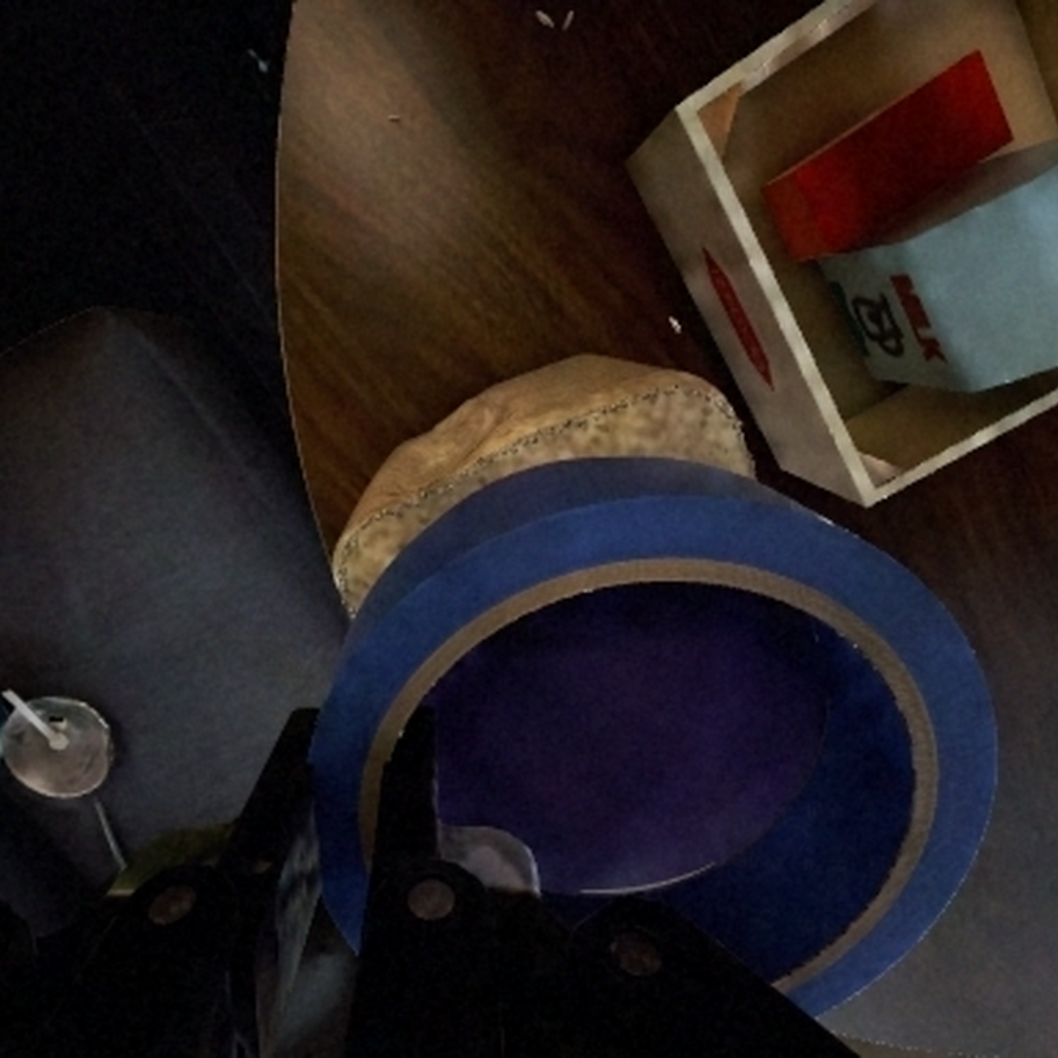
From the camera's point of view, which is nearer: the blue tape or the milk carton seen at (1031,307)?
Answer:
the blue tape
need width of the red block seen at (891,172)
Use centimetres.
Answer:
3.0cm
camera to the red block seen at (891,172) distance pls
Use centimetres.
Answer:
20.7cm
